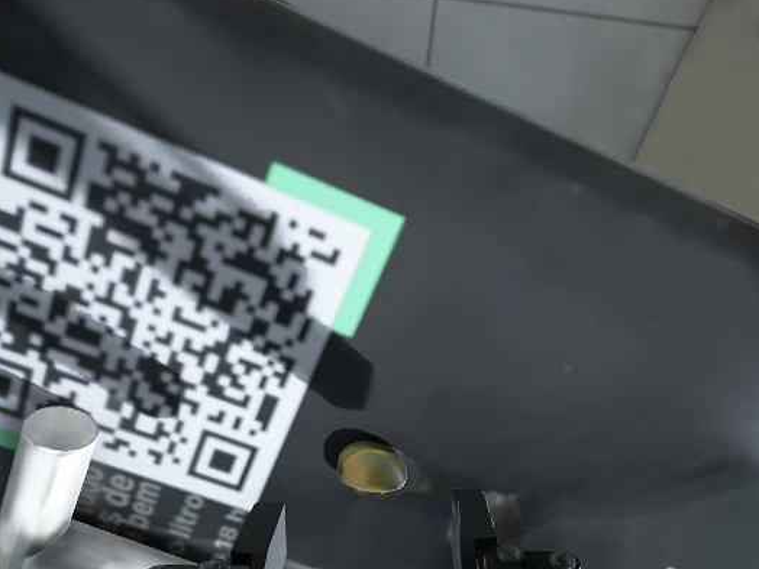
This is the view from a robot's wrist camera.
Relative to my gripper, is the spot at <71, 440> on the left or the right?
Left

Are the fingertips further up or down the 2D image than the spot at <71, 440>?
Down

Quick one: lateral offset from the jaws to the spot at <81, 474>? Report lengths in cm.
7.7 centimetres left

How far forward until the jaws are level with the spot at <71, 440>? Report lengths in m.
0.024 metres

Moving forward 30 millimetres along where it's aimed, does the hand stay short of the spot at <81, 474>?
No

